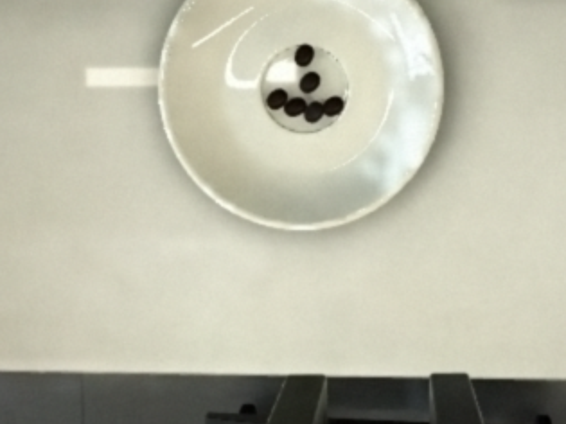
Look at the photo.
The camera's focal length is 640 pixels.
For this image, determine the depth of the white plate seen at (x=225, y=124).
289 mm

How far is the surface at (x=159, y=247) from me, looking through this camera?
308 mm

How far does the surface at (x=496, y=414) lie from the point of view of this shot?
1144 mm

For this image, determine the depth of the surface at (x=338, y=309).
294 mm

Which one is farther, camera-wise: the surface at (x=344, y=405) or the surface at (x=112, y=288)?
The surface at (x=344, y=405)

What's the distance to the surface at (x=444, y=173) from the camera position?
276 mm

